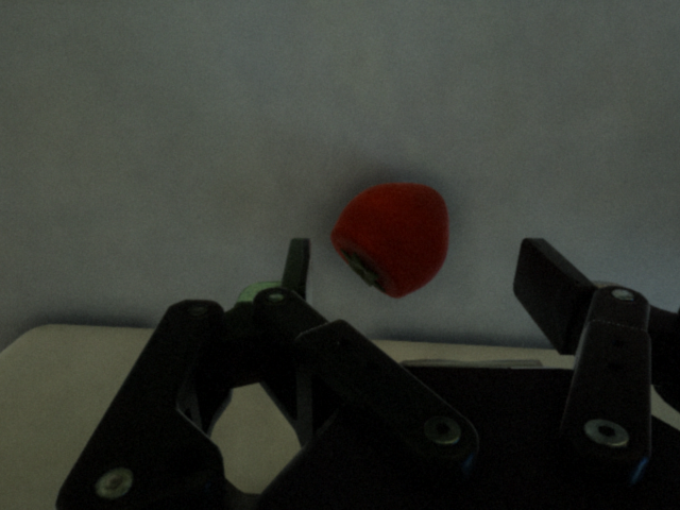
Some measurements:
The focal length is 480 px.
1. From where this photo was taken, how far away is the red toy strawberry at pixel [409, 244], in cm? A rough figure will do. Tell me briefly.
That's 17 centimeters.
2. From where this photo was taken, how far away is the surface at [163, 303], in cm? A rough figure will do. Tell me briefly.
That's 23 centimeters.
3. From where this photo was taken, how far away is the surface at [677, 508], in cm? A rough figure will do. Tell me briefly.
That's 7 centimeters.
